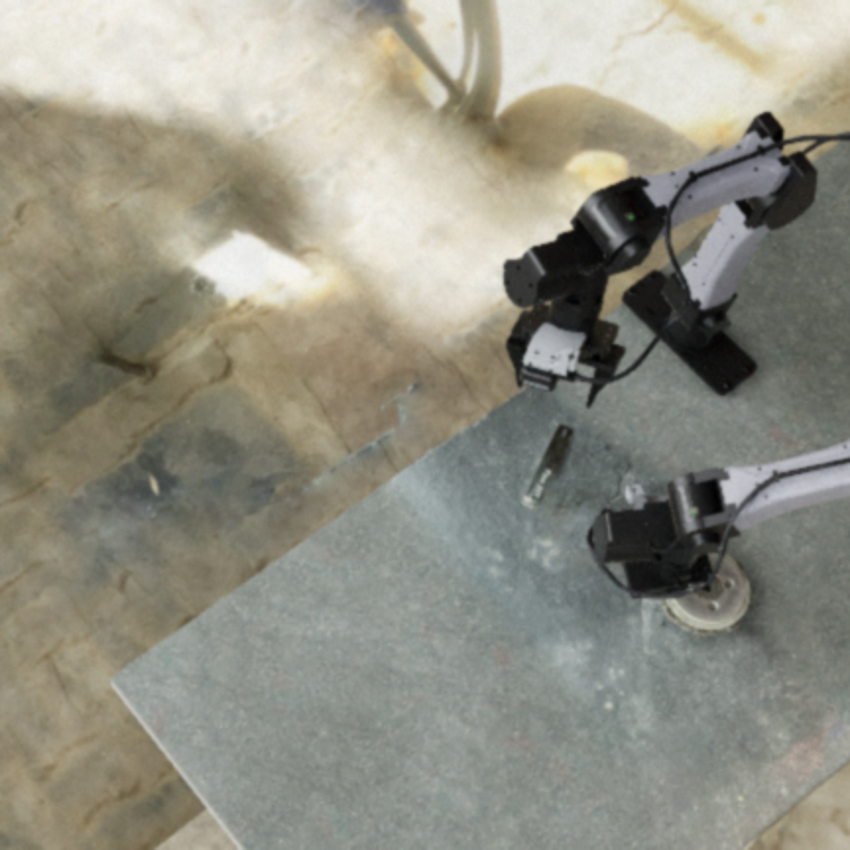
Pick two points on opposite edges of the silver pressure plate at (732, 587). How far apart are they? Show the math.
Physical size ≈ 10.1 cm
Edge pixels: (686, 623), (745, 575)
Size in the image = sqrt((745 - 686)^2 + (623 - 575)^2) = 76 px
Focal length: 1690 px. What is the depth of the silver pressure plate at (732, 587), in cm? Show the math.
Distance from the camera = focal length * physical size / size in the image = 1690 * 10.1 / 76 = 224.6 cm
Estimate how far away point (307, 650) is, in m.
2.154
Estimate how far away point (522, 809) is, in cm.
206.3
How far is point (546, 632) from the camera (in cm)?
215.8
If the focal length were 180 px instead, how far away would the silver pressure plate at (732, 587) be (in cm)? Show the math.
Distance from the camera = focal length * physical size / size in the image = 180 * 10.1 / 76 = 23.9 cm
